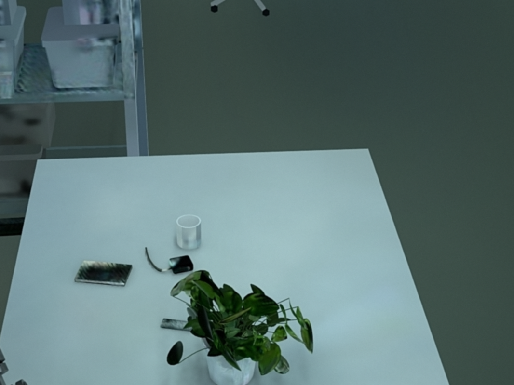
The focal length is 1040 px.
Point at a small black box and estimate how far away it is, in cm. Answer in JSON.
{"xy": [176, 267], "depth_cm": 320.3}
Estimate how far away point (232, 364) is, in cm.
267.4
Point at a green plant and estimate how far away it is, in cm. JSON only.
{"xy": [232, 344], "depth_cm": 266.4}
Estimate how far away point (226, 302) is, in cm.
265.1
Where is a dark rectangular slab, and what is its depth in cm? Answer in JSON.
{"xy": [95, 275], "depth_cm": 319.3}
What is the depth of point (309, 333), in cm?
269.3
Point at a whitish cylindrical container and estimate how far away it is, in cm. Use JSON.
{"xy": [192, 237], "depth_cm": 330.5}
